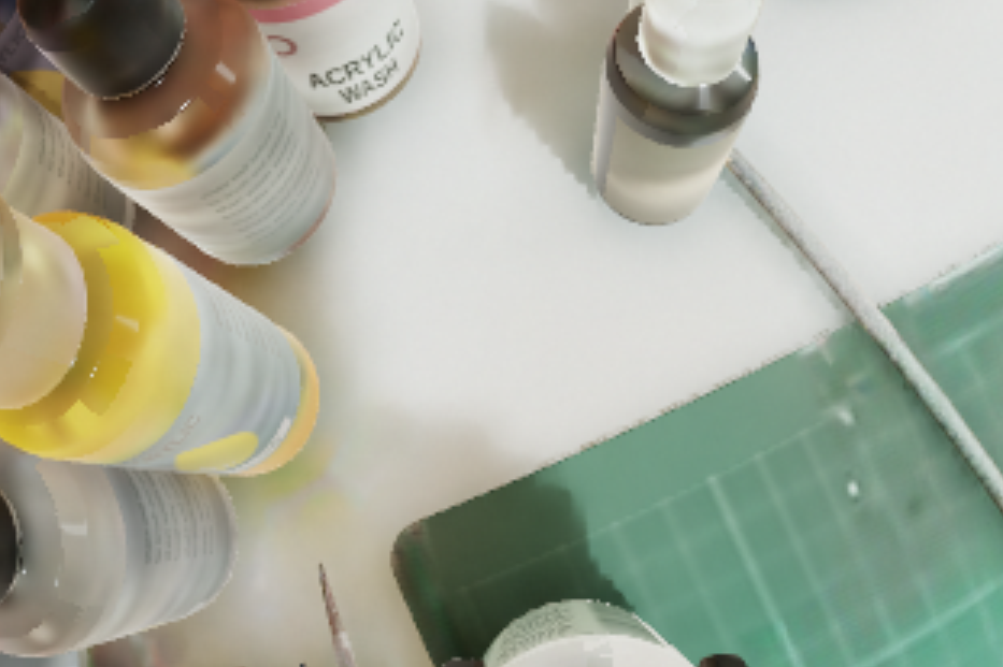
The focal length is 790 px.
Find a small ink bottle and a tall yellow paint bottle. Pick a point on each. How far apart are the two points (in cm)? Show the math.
Small ink bottle: pixel (695, 37), depth ≈ 9.6 cm
Tall yellow paint bottle: pixel (127, 336), depth ≈ 7.8 cm
Difference in the image plane ≈ 7.5 cm
Depth difference = 9.6 - 7.8 = 1.8 cm
Total distance = √(difference in the image plane² + depth difference²) = √(7.5² + 1.8²) = 7.7 cm
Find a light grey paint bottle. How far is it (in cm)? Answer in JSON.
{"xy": [49, 571], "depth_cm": 8.5}
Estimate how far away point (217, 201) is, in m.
0.121
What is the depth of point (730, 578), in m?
0.137
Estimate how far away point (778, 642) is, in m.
0.134
